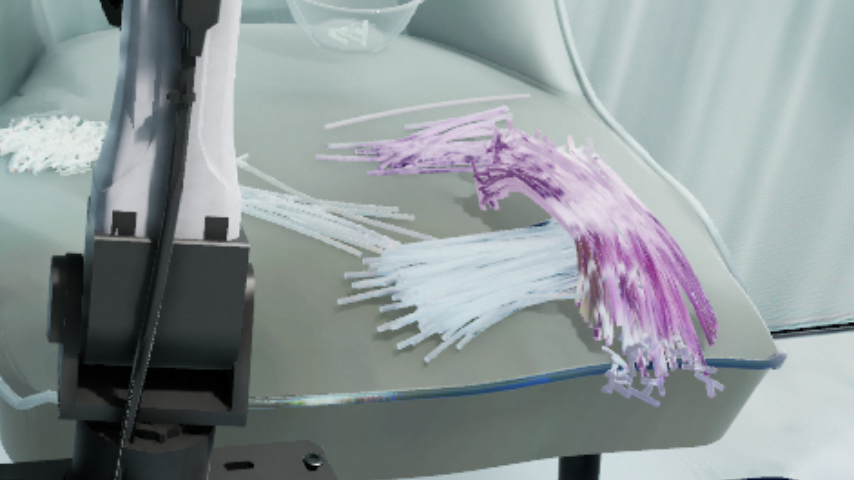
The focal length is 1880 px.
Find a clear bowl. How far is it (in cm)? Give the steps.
Location: (354, 19)
Edge pixels: (286, 0), (424, 0)
Apparent size = 424 - 286 = 138 px
Physical size: about 9.2 cm
Distance = focal length * physical size / apparent size = 1880 * 9.2 / 138 = 125.3 cm
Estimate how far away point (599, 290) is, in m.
1.028
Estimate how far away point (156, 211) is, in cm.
79.1
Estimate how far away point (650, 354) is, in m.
1.027
